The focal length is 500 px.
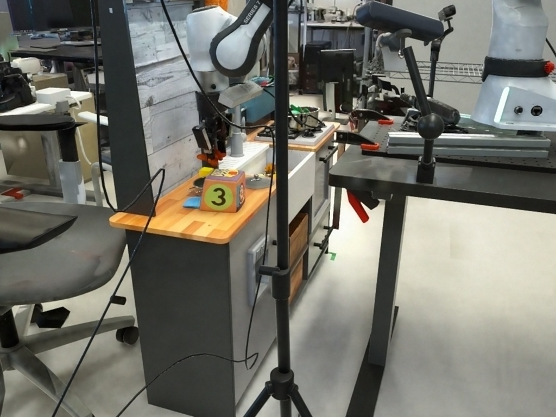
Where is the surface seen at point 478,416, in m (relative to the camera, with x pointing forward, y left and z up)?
(1.345, -0.540, -0.561)

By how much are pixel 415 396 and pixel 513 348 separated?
0.426 metres

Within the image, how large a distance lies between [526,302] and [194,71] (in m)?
1.474

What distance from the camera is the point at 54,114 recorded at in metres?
1.418

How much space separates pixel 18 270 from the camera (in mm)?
1117

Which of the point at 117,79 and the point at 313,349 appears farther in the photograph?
the point at 313,349

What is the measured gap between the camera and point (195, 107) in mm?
1363

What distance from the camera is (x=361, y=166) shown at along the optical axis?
1.060 metres

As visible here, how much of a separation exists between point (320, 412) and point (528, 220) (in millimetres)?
1708

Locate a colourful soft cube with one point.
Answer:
(227, 190)

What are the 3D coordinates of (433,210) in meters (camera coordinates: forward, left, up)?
(2.636, -0.821, -0.013)

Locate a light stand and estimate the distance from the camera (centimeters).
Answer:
(281, 277), 79.3 centimeters

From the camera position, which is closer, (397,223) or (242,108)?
(397,223)

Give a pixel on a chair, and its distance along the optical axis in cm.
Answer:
[38, 224], 62.8 cm

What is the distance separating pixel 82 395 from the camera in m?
1.413

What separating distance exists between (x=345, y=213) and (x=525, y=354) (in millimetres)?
1198

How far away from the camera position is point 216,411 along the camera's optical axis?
130.5 centimetres

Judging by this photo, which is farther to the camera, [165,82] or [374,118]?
[374,118]

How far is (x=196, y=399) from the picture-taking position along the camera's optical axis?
131.4cm

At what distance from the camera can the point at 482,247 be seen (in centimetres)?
224.9
